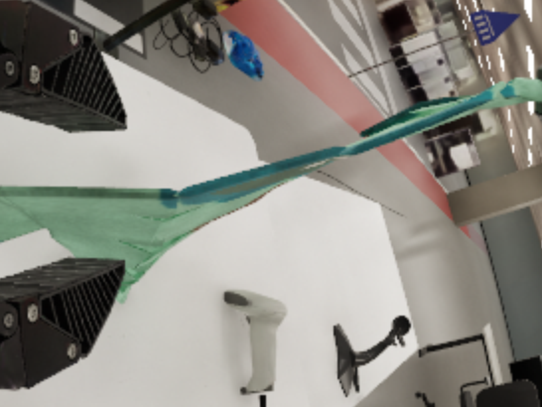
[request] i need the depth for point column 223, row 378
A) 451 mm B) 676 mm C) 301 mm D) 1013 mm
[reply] B
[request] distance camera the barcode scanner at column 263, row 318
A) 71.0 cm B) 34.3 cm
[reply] A
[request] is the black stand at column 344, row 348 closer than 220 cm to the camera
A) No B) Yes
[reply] B
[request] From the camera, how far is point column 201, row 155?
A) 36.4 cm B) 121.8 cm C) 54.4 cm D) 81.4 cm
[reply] D
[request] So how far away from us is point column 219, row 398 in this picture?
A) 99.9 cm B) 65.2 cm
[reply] B
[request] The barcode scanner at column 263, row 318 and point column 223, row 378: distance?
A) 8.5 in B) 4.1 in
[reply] B
